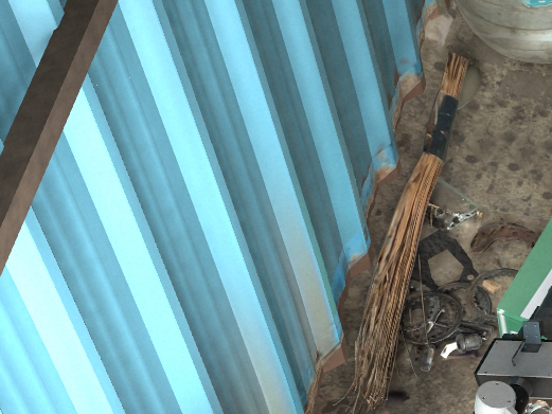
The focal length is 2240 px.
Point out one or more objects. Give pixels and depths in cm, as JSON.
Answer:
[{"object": "rusty brown brake shoe", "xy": [488, 232], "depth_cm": 386.0}]

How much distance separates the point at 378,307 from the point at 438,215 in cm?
26.6

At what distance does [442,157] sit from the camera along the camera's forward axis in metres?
3.93

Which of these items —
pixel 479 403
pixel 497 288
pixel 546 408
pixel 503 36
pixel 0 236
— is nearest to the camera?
pixel 0 236

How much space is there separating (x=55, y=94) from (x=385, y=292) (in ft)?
4.34

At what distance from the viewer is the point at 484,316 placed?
12.324 ft

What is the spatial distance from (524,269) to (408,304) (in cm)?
25.6

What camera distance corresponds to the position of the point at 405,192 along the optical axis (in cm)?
388.9

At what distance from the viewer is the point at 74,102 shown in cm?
256.8

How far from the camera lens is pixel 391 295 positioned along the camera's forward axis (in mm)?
3750

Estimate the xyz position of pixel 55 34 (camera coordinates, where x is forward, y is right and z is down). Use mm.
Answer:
(2590, -255, -200)

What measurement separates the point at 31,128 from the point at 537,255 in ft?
4.46

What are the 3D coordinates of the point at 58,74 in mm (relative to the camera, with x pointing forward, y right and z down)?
(2545, -247, -151)

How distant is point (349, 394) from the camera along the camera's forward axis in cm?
361.7

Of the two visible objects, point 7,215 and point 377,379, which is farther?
point 377,379

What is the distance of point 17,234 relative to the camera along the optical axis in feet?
8.04

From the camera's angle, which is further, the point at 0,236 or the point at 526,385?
the point at 526,385

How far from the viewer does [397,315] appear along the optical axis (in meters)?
3.75
